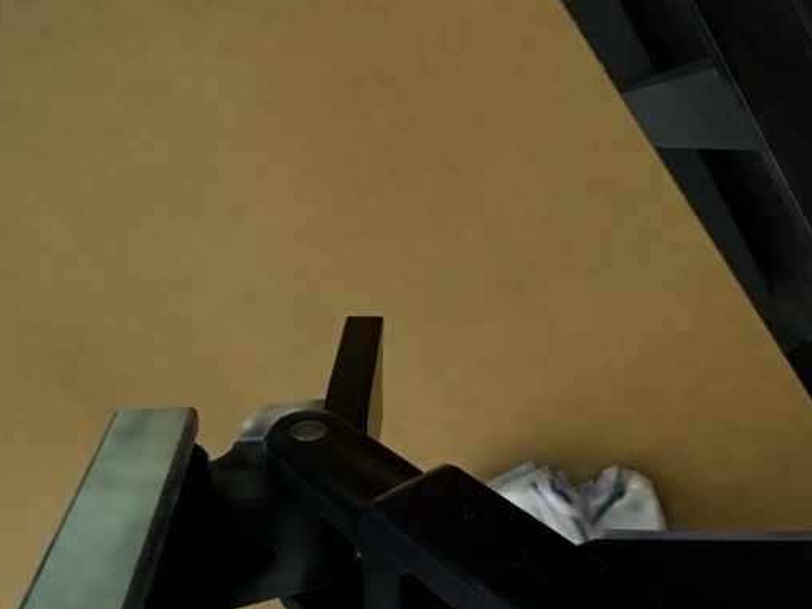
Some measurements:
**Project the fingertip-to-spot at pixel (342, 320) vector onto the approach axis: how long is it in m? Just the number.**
0.257

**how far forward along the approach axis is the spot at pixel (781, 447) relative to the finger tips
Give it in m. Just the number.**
0.235

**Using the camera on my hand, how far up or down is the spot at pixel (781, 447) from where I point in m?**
0.175 down

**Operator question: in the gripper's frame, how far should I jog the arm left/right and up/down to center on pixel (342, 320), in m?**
0.086 to the left, 0.112 down

